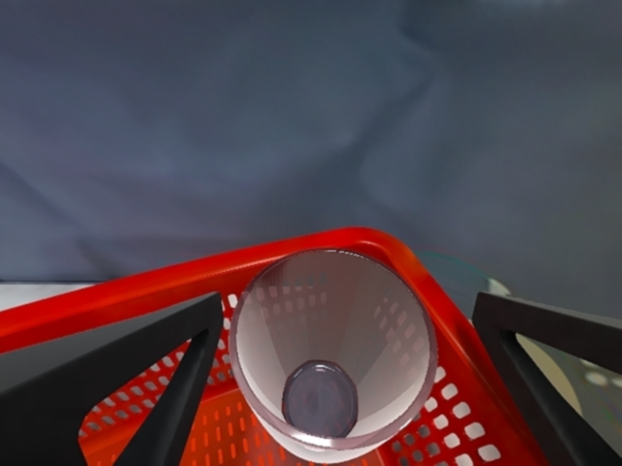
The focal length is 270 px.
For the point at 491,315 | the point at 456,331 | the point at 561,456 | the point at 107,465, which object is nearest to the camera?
the point at 561,456

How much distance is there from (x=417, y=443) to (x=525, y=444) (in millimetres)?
66

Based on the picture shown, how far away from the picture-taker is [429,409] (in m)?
0.191

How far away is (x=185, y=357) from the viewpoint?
8.5 cm

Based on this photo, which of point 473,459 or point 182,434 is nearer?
point 182,434

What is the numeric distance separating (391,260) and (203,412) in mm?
165

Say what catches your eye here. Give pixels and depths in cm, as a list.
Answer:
- glass (317, 322): 16.5 cm

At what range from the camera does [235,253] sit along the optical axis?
0.147 metres

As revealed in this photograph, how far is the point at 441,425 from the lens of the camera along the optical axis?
184 millimetres

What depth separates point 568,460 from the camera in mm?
68

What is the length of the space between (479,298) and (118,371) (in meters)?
0.112

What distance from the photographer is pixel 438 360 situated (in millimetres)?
120

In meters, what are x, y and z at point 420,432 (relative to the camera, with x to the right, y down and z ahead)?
(0.075, 0.136, 0.181)

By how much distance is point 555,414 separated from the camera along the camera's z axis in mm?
73

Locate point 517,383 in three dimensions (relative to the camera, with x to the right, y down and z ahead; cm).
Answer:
(6.4, 4.7, 8.3)

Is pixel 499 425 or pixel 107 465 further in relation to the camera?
pixel 107 465

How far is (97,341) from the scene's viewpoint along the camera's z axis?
0.161 ft

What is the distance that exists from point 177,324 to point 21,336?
0.345ft
